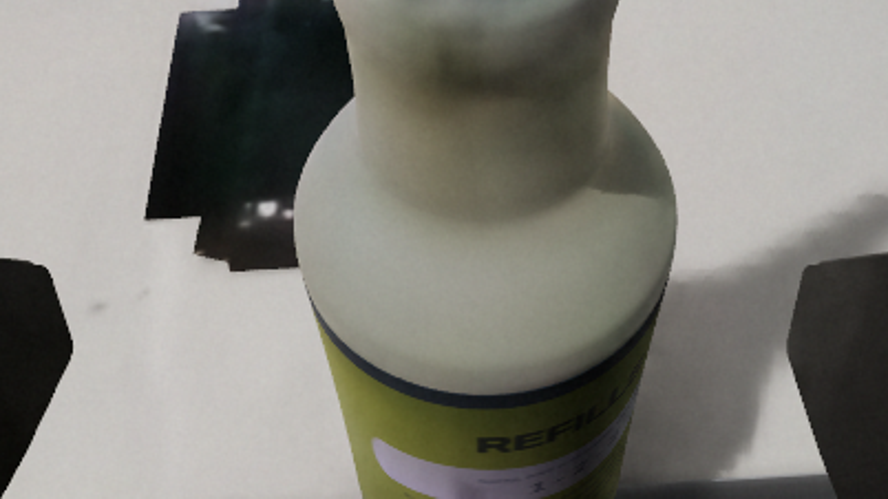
Measured at the fingertips, my distance to the spray bottle at pixel (540, 195) is 5.4 centimetres.
The separation between the fingertips and point (210, 137) measures 27.2 centimetres.
From the fingertips, the nearer of point (506, 98) and point (131, 104) is point (506, 98).
